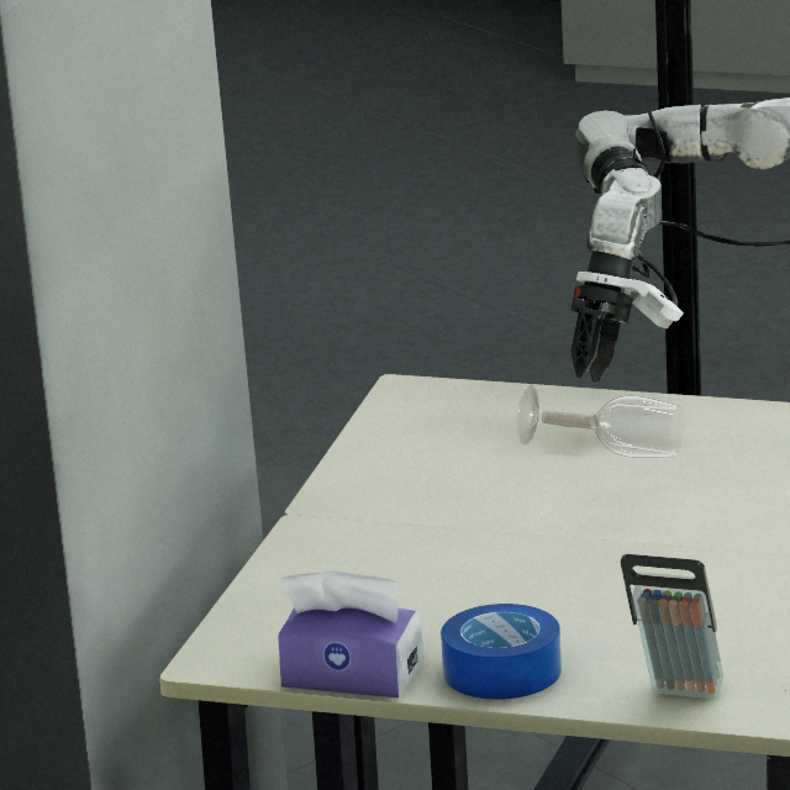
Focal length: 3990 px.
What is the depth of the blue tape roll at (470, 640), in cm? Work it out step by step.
True size ≈ 11.8 cm
Opposite edges: (441, 654), (560, 648)
Size in the image = √((560 - 441)² + (654 - 648)²) = 119 px
Depth = focal length · true size / size in the image = 3990 · 11.8 / 119 = 395.6 cm
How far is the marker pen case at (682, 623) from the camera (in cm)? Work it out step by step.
True size ≈ 7.8 cm
Opposite edges: (640, 632), (715, 617)
Size in the image = √((715 - 640)² + (632 - 617)²) = 76 px
Depth = focal length · true size / size in the image = 3990 · 7.8 / 76 = 409.5 cm
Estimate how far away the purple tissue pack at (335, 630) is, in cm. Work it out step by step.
True size ≈ 14.4 cm
Opposite edges: (282, 626), (423, 639)
Size in the image = √((423 - 282)² + (639 - 626)²) = 142 px
Depth = focal length · true size / size in the image = 3990 · 14.4 / 142 = 404.6 cm
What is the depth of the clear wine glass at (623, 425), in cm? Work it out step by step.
True size ≈ 18.7 cm
Opposite edges: (517, 413), (683, 432)
Size in the image = √((683 - 517)² + (432 - 413)²) = 167 px
Depth = focal length · true size / size in the image = 3990 · 18.7 / 167 = 446.8 cm
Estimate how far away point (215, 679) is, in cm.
400.9
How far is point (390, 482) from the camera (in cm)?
442.8
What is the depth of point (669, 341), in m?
5.55
